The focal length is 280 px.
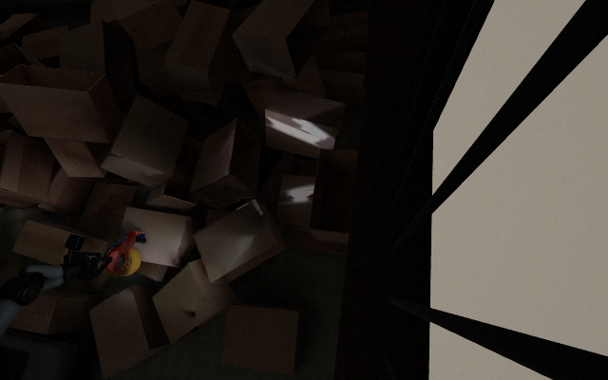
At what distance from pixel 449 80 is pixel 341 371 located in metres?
0.565

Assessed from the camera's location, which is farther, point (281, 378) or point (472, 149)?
point (281, 378)

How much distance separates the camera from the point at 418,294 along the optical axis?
1.933 ft

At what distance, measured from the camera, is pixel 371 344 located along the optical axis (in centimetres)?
57.5

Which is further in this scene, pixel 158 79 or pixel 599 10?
pixel 158 79

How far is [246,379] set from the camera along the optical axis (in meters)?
1.040

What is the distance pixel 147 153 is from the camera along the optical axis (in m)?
0.931

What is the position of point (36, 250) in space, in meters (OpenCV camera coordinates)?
(-1.067, 0.241, 1.126)

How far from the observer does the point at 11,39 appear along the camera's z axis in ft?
4.924

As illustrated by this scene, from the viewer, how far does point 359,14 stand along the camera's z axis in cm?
124.5

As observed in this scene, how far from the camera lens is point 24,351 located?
103.6cm

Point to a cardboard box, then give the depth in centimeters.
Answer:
(66, 101), 86.7 centimeters

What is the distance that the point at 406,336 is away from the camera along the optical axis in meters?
0.569

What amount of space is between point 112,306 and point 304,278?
75.0cm

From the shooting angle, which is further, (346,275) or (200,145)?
(200,145)

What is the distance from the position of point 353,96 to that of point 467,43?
1083mm

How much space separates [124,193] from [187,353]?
2.634 ft

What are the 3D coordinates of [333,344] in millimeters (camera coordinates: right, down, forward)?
(109, 561, 1025)
